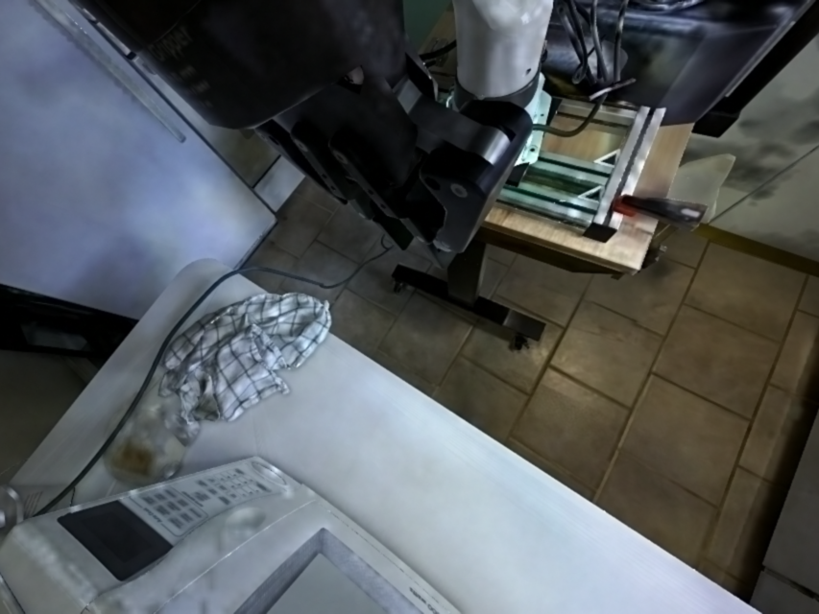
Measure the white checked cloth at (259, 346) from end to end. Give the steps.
Actual size ≈ 36.5 cm
Edges: (160, 396), (330, 312)
Size in the image = √((330 - 160)² + (396 - 312)²) = 190 px
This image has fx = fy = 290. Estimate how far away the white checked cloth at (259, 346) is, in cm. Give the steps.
Distance = focal length × actual size / size in the image = 290 × 36.5 / 190 = 55.7 cm
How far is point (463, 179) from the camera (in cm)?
8.0
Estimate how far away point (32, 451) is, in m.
0.94
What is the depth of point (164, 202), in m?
1.06
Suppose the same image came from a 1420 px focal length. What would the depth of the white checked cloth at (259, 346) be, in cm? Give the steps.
Distance = focal length × actual size / size in the image = 1420 × 36.5 / 190 = 272.8 cm
